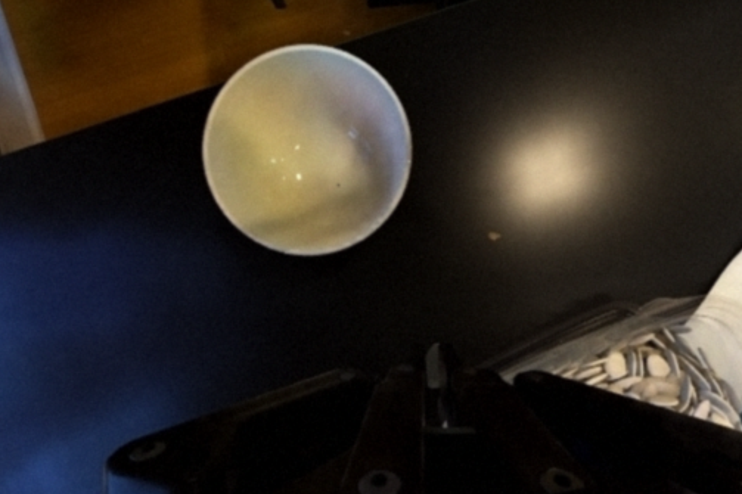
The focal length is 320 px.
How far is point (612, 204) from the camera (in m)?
0.239
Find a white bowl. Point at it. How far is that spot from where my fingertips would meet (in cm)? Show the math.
Where the fingertips would meet: pixel (435, 366), depth ≈ 14.7 cm
White bowl: pixel (329, 152), depth ≈ 23.2 cm
Ahead = object depth - fingertip depth = 23.2 - 14.7 = 8.5 cm
Right of the fingertips ≈ -7.1 cm
Down from the fingertips ≈ -12.7 cm
Distance = √(ahead² + right² + down²) = √(8.5² + (-7.1)² + (-12.7)²) = 16.9 cm
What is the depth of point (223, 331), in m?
0.243
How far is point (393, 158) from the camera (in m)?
0.207
